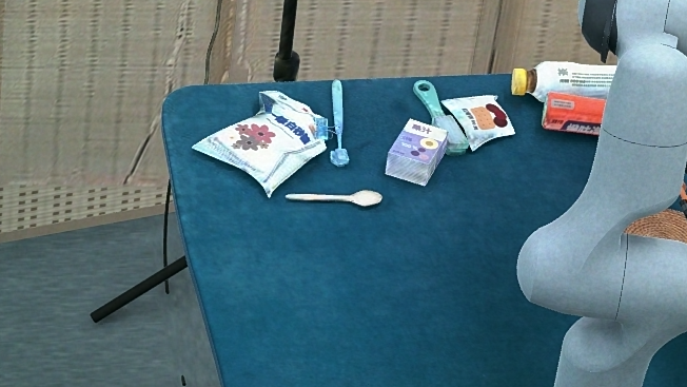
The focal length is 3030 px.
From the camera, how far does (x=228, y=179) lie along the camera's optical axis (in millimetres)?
4340

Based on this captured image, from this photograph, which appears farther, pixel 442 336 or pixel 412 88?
pixel 412 88

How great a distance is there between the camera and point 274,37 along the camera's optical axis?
5.114 m

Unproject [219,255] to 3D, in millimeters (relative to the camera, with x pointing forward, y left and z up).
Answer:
(4218, 172, -87)

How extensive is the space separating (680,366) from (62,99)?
1359 millimetres

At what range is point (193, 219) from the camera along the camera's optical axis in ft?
14.006

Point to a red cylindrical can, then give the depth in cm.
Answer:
(566, 116), 445.5 cm

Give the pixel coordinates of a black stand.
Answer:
[289, 70]

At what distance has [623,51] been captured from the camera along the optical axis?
12.065ft

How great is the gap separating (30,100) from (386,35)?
2.042 ft

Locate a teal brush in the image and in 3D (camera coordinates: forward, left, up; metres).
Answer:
[458,138], at (4.424, -0.169, 0.080)

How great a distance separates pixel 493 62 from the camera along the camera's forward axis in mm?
5275

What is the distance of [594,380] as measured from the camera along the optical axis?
3807 millimetres

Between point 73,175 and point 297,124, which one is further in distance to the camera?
point 73,175

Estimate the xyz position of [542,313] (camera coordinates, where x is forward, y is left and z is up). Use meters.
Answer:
(4.191, -0.275, -0.166)

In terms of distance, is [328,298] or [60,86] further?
[60,86]

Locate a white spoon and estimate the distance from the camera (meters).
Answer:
(357, 198), 4.330 meters

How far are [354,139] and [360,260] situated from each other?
0.261m

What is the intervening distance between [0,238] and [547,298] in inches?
66.82

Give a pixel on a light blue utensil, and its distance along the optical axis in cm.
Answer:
[341,155], 438.1 cm

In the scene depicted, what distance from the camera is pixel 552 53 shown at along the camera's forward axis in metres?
5.283

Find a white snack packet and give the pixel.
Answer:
(469,114)

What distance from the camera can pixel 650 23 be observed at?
3675mm
